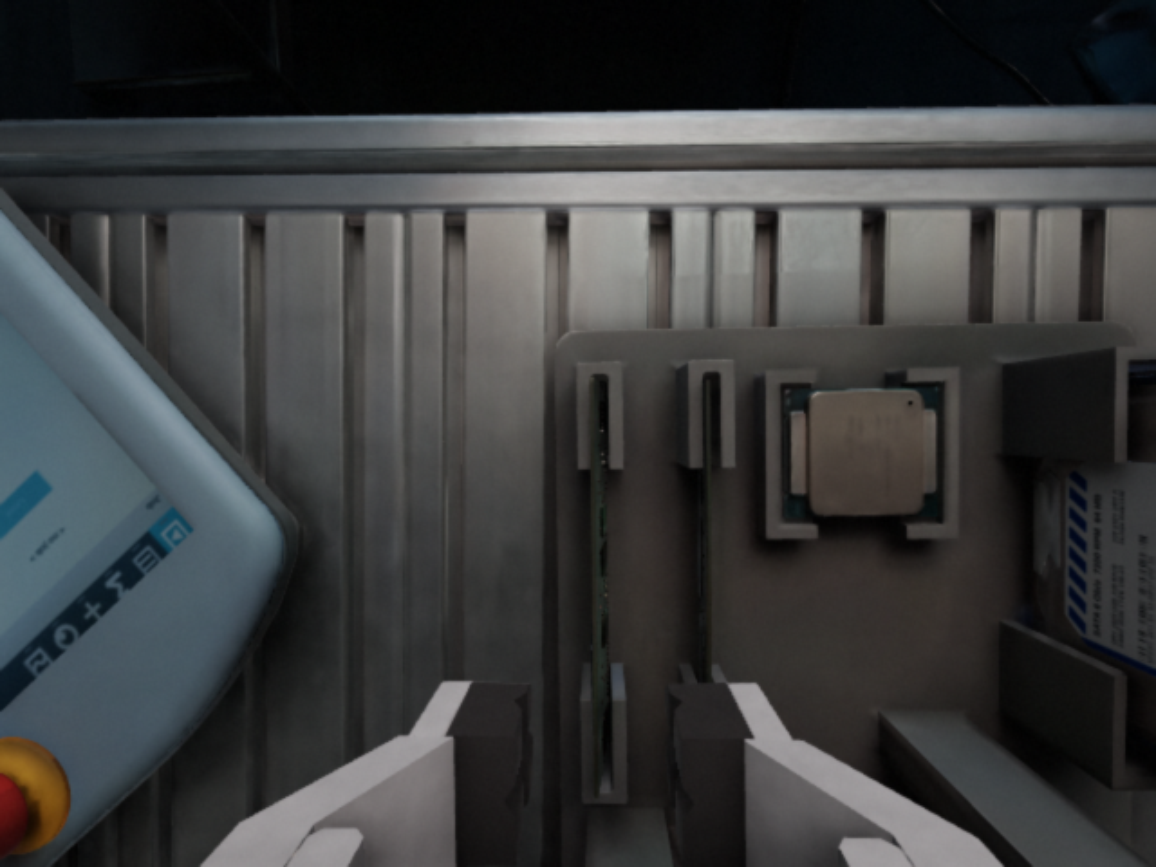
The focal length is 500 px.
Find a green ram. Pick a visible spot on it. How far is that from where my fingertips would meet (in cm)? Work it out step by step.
Where the fingertips would meet: at (598, 719), depth ≈ 8.5 cm
Green ram: at (595, 398), depth ≈ 15.9 cm
Forward = object depth − fingertip depth = 15.9 − 8.5 = 7.4 cm
Right of the fingertips ≈ 0.2 cm
Down from the fingertips ≈ -6.0 cm
Straight-line distance = √(forward² + right² + down²) = √(7.4² + 0.2² + (-6.0)²) = 9.5 cm
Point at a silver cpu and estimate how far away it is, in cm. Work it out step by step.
Location: (853, 443)
Edges: (782, 453), (937, 451)
Size in pixels = √((937 − 782)² + (453 − 451)²) = 155 px
Physical size ≈ 5.1 cm
Depth = focal length × physical size ÷ size in pixels = 500 × 5.1 ÷ 155 = 16.5 cm
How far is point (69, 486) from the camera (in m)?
0.161
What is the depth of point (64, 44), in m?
1.048
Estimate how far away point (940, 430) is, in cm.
17.0
